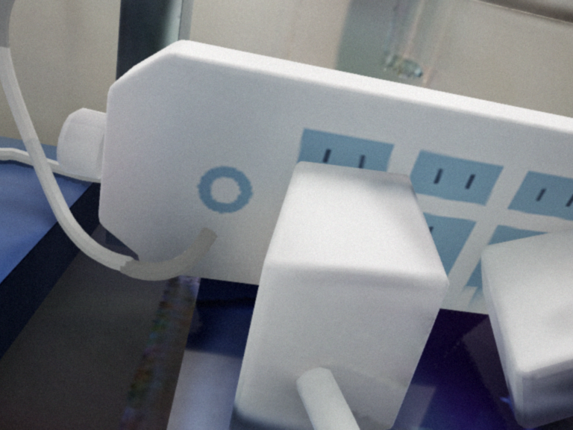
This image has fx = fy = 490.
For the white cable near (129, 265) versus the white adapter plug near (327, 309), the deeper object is the white cable.
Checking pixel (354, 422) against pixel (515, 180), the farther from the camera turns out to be pixel (515, 180).
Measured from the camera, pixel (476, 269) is 19.1 cm away.
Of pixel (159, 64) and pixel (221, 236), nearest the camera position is pixel (159, 64).
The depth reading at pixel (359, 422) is 12.8 cm.
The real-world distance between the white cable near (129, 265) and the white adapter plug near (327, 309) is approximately 8.8 cm.
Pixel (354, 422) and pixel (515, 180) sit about 10.7 cm from each other.
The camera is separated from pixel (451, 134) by 15.9 cm.
